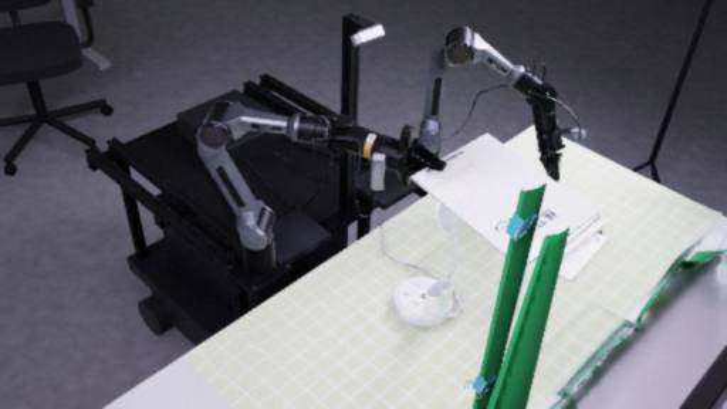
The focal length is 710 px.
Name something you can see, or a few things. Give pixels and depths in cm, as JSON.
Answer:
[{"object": "white book", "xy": [592, 233], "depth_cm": 185.6}, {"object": "white desk lamp", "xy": [413, 293], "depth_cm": 165.2}, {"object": "white booklet", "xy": [572, 264], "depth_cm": 178.4}]

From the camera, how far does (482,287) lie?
1.716 meters

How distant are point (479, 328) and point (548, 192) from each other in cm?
41.8

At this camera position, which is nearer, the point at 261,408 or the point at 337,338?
the point at 261,408

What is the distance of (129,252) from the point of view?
2848mm

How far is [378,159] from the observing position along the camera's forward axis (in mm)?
1334

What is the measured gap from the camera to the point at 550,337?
5.254ft

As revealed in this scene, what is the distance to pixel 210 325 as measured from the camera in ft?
7.356

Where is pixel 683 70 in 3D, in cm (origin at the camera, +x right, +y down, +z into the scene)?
(116.1, -48.6, 258.2)

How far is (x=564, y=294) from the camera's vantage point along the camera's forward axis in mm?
1706

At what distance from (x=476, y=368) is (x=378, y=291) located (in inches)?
11.87

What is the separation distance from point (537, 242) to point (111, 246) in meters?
2.088

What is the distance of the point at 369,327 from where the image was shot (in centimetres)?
160.7

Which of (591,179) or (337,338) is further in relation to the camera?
(591,179)

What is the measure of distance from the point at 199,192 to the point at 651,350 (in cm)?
123.9

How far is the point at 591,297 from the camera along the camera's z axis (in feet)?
5.585

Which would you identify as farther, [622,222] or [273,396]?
[622,222]

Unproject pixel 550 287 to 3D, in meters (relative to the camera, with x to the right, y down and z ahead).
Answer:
(0.218, 0.097, 0.833)
